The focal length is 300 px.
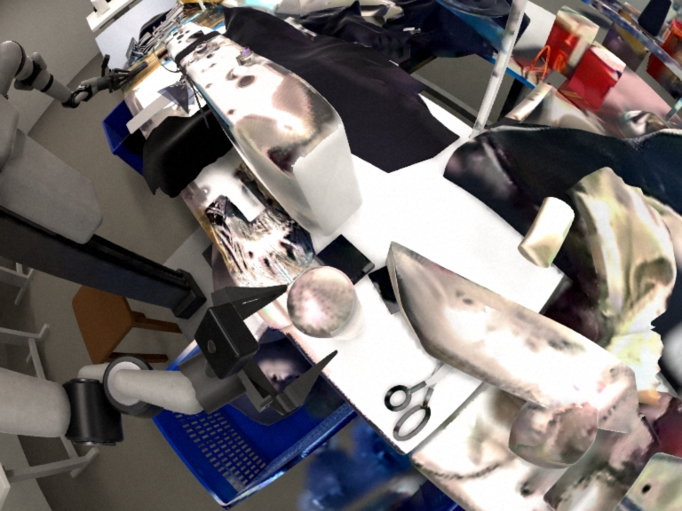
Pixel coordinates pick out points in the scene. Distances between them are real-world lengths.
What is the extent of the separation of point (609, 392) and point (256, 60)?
709mm

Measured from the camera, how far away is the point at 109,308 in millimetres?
848

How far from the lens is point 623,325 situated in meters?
0.314

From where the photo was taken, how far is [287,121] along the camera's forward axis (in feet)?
1.073

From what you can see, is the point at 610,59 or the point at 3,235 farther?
the point at 610,59

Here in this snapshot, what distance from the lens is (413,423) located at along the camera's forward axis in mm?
392

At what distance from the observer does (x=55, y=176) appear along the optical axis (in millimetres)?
389

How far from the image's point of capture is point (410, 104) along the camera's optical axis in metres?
0.547

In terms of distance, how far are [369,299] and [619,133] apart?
0.771 metres

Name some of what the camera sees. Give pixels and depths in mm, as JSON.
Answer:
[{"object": "red carton", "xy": [598, 59], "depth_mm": 400}, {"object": "white sewing machine", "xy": [290, 159], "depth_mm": 322}, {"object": "blue plastic crate", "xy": [265, 439], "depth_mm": 1071}]

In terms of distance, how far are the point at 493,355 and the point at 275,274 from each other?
348mm

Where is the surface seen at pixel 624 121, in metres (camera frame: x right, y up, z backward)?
(0.726, 0.342, -0.460)

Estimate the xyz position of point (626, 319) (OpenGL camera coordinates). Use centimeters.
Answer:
(44.9, -10.1, -30.9)

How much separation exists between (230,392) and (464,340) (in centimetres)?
27.2

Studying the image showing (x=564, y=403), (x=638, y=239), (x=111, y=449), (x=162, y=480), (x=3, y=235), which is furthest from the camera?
(x=111, y=449)

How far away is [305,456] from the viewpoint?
2.182 ft

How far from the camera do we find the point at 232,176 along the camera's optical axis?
0.561 meters

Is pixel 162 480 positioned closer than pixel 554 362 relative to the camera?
No
